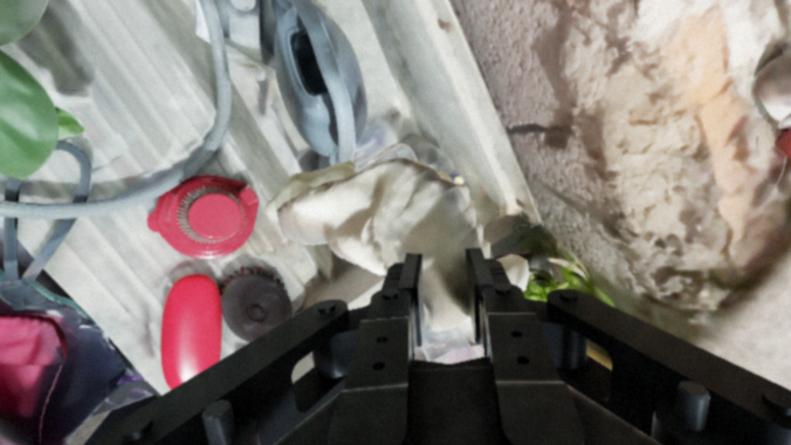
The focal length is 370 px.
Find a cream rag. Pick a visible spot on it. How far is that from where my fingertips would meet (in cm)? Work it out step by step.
Where the fingertips would meet: pixel (445, 280), depth ≈ 15.2 cm
Cream rag: pixel (410, 190), depth ≈ 16.5 cm
Ahead = object depth − fingertip depth = 16.5 − 15.2 = 1.3 cm
Right of the fingertips ≈ -1.5 cm
Down from the fingertips ≈ -3.7 cm
Straight-line distance = √(ahead² + right² + down²) = √(1.3² + (-1.5)² + (-3.7)²) = 4.2 cm
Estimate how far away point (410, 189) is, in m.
0.17
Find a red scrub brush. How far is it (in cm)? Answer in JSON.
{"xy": [181, 339], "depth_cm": 39.7}
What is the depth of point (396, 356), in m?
0.08
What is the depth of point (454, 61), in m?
0.45
